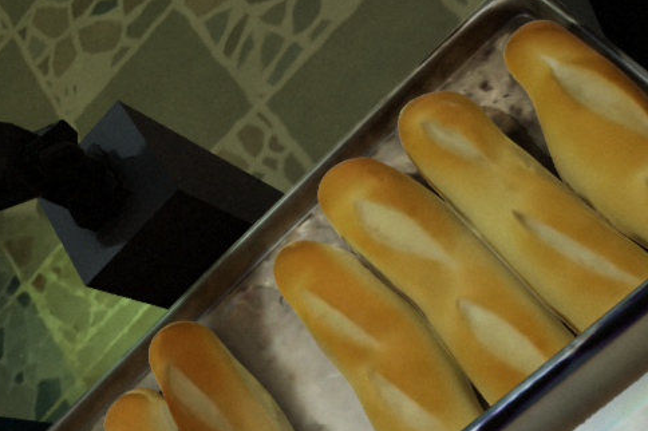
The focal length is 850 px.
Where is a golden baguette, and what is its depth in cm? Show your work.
Pixel: (517, 340)
Edge pixels: (404, 296), (475, 233)
Apparent size = √((475 − 404)² + (296 − 233)²) = 95 px
True size ≈ 6.8 cm
Distance = focal length × true size ÷ apparent size = 850 × 6.8 ÷ 95 = 60.8 cm
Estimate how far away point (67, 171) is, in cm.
76.5
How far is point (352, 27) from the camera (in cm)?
185.9
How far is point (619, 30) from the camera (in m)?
1.029
